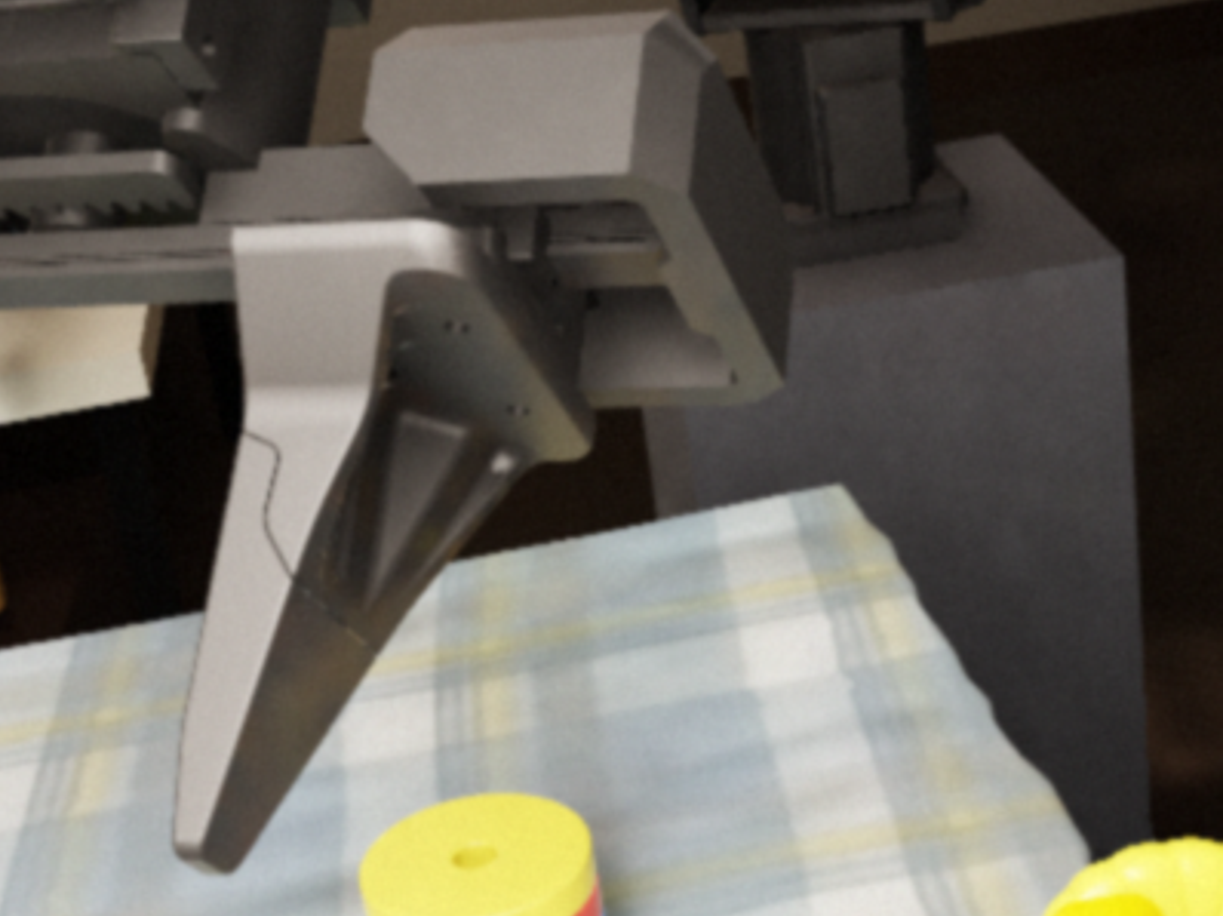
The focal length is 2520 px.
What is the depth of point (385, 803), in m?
0.529
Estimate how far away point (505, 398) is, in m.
0.322
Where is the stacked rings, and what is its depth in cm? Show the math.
Position in the image: (456, 896)
Endpoints: (362, 898), (592, 852)
Size in pixels = √((592 - 362)² + (898 - 852)²) = 235 px
True size ≈ 4.2 cm
Distance from the camera = focal length × true size / size in pixels = 2520 × 4.2 / 235 = 45.0 cm
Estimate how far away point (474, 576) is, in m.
0.621
